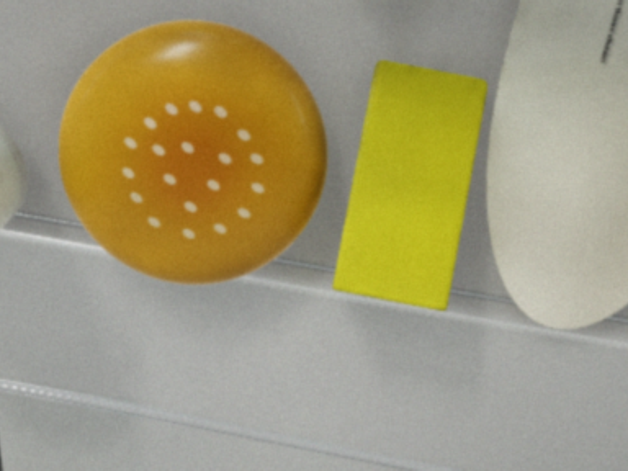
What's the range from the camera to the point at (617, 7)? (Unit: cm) 19.6cm
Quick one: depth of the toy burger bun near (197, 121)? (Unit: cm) 20.3cm
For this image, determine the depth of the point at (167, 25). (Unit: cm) 20.5cm
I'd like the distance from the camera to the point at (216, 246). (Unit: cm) 21.5cm
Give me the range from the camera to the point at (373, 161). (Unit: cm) 20.7cm
